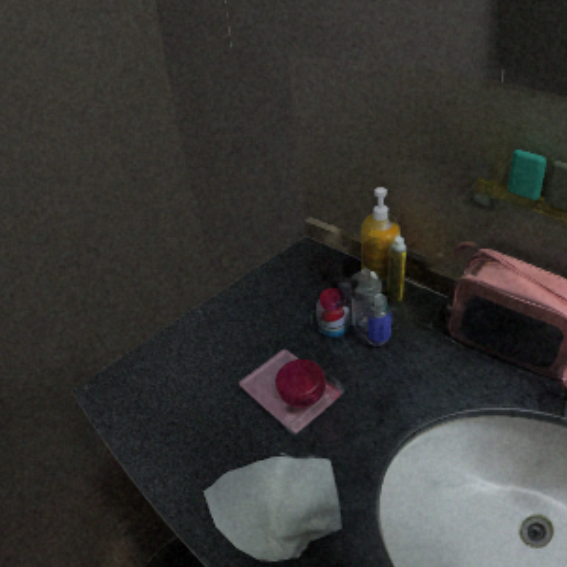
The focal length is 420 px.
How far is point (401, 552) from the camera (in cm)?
52.9
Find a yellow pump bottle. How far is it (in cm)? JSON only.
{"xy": [380, 221], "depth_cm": 72.0}
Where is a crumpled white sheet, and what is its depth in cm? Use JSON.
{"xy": [272, 494], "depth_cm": 47.6}
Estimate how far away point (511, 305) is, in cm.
56.5
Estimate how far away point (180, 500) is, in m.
0.471
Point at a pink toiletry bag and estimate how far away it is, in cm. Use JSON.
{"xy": [509, 319], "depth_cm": 57.9}
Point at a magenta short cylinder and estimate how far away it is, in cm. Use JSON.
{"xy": [289, 380], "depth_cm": 59.5}
